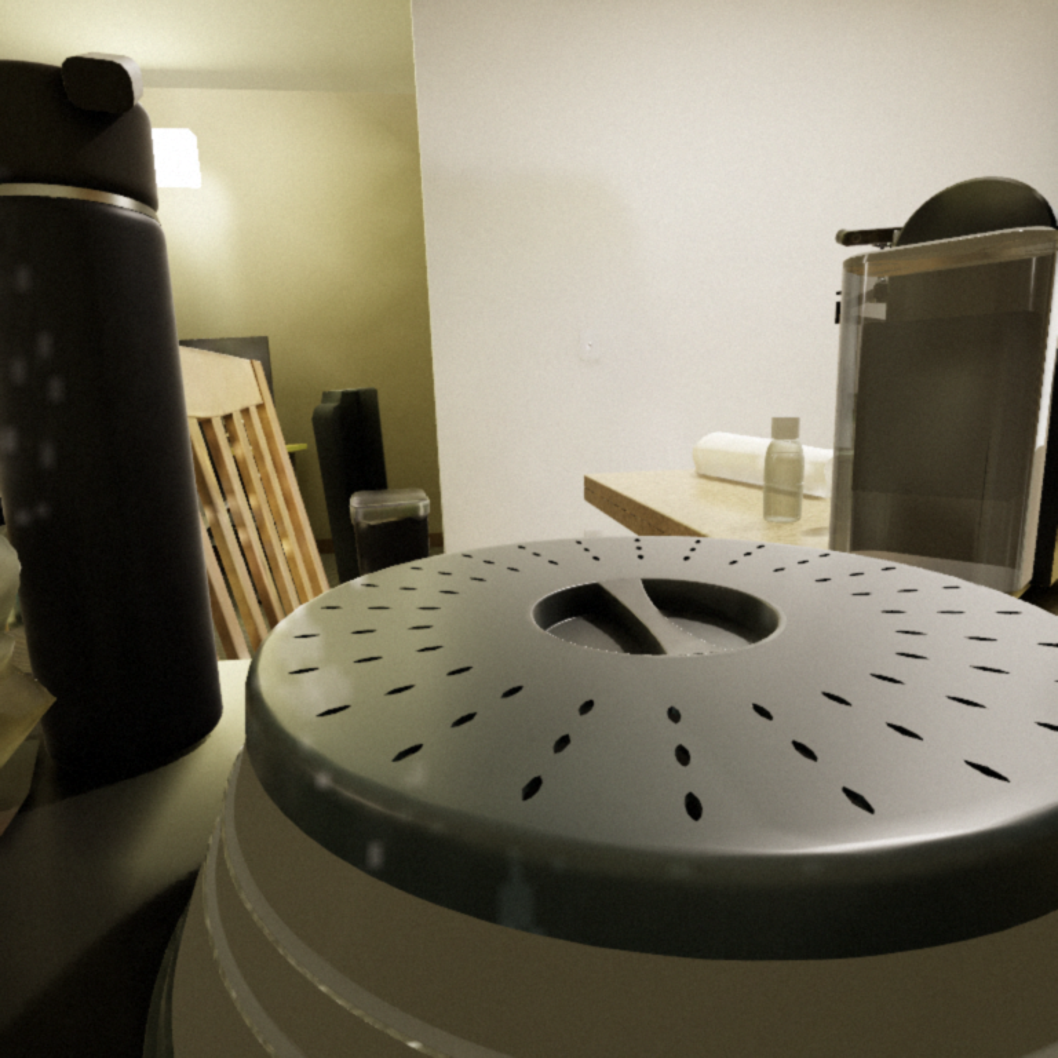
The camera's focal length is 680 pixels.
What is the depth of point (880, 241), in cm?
135.4
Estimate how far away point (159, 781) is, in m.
0.266
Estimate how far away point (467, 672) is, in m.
0.150
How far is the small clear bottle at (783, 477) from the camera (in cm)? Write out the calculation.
Physical size ≈ 7.5 cm
Edges: (783, 439), (783, 523)
Apparent size = 523 − 439 = 84 px
Depth = focal length × physical size ÷ apparent size = 680 × 7.5 ÷ 84 = 60.7 cm
